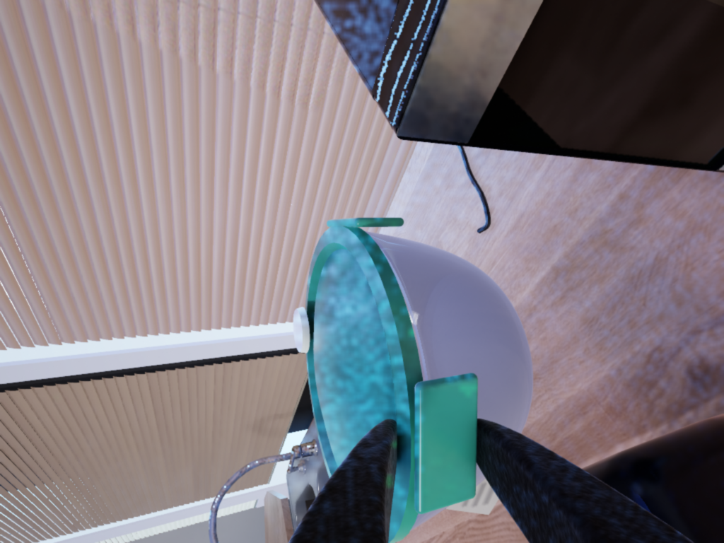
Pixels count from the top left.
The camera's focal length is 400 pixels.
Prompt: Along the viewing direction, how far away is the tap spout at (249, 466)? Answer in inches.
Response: 45.7 inches

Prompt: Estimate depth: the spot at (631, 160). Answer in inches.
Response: 7.7 inches

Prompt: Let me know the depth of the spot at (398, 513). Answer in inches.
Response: 5.4 inches

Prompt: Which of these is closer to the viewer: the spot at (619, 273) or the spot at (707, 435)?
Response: The spot at (707, 435)

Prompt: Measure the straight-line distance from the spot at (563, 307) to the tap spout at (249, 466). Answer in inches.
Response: 42.4 inches

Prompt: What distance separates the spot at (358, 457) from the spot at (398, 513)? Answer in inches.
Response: 2.0 inches

